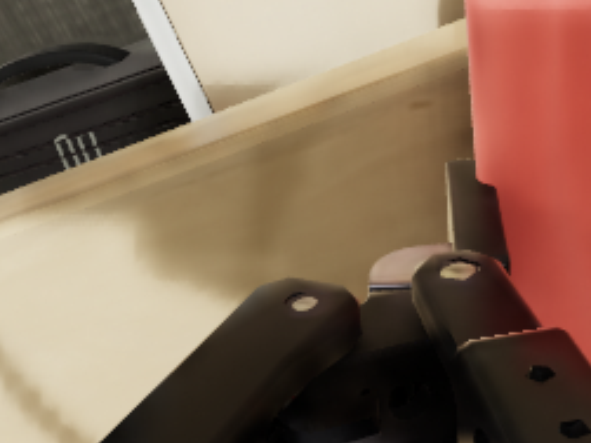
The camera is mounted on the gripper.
> Out of pixel (95, 192) and pixel (3, 137), which one is the farther away?
pixel (3, 137)
> Measure how far pixel (90, 71) and pixel (530, 279) are from each other. (in centimeters) Round it.
82
> How far is it from pixel (427, 159) over to pixel (95, 192) (centimeters)? Round it.
6
> hey which is further back, pixel (535, 177) or pixel (427, 159)
pixel (427, 159)
> What is the direct line distance between pixel (71, 246) and pixel (535, 177) (centimeters)? Round it.
10
> Estimate the distance from the camera to pixel (530, 279). (in centimeters) Round it.
16
> How far does the camera sit from pixel (90, 71) (centimeters)? Round it.
93
